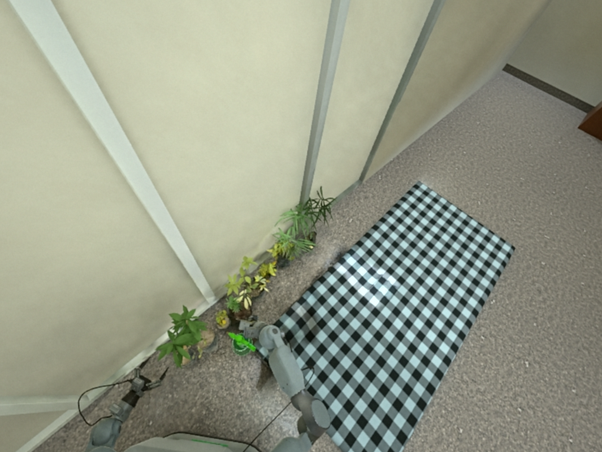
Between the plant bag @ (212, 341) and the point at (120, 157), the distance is 1.17 m.
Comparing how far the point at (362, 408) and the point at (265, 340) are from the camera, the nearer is the point at (265, 340).
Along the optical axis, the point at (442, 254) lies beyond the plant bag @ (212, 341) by 0.52 m.
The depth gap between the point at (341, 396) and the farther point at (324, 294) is 0.29 m.
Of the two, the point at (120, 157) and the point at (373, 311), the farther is the point at (373, 311).
